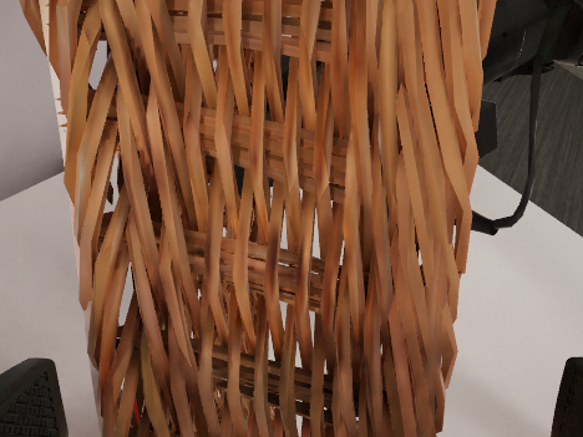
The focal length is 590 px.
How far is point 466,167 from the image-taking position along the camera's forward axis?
9.1cm

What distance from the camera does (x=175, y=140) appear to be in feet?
0.329

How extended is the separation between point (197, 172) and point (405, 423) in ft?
0.200

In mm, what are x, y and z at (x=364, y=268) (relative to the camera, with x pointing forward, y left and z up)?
(111, -14, -9)

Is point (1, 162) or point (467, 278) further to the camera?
point (467, 278)

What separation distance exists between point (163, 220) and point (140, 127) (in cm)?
1.8

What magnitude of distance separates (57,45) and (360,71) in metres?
0.048

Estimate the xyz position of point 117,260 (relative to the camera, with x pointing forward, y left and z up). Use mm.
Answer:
(111, 32, -8)

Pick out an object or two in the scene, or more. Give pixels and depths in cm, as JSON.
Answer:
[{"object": "brown wicker basket", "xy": [434, 45], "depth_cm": 8.5}]

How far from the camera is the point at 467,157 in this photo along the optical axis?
90 mm

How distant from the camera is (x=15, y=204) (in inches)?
19.70

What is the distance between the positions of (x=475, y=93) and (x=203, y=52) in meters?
0.042

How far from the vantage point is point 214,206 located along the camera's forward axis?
107 mm

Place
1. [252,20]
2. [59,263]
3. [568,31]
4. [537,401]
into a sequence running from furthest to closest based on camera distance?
[537,401]
[59,263]
[568,31]
[252,20]

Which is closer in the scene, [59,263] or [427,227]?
[427,227]

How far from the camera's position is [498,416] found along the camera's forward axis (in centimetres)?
54.9

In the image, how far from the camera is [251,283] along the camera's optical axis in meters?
0.112

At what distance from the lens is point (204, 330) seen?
0.116m
